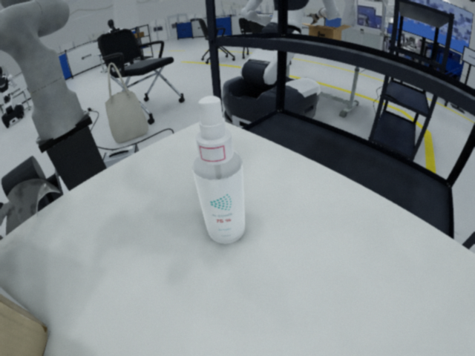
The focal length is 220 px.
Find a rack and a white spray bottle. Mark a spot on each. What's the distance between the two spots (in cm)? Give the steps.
Rack: pixel (390, 143), depth: about 136.0 cm
White spray bottle: pixel (226, 219), depth: about 18.2 cm
Gap across the image: about 122.9 cm
Depth gap = 136.0 - 18.2 = 117.8 cm
Total distance = sqrt(gap across the image^2 + depth gap^2) = sqrt(122.9^2 + 117.8^2) = 170.2 cm
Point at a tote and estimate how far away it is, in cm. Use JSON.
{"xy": [125, 115], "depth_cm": 142.8}
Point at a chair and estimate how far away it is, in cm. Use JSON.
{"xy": [120, 53], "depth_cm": 134.7}
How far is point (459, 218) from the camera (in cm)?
79.9
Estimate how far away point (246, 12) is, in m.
1.368
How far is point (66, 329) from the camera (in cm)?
12.5
